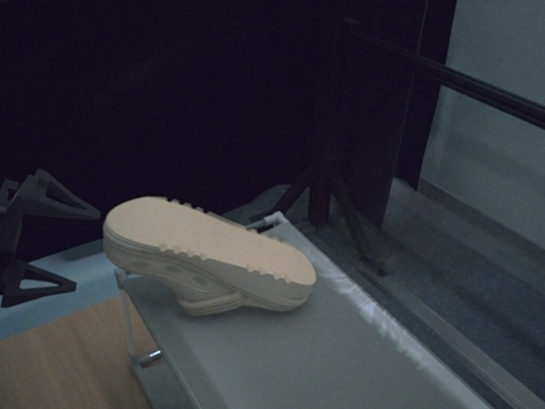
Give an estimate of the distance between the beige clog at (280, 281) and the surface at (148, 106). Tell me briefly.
1.29m or so.
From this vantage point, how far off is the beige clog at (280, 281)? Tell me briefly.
Looks like 0.63m.
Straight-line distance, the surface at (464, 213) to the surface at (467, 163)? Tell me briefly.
Estimated: 0.22m.
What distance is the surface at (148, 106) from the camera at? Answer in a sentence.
It's 1.78m away.
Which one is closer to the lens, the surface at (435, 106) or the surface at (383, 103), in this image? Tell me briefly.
The surface at (383, 103), it seems.
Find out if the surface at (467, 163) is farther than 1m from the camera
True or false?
True
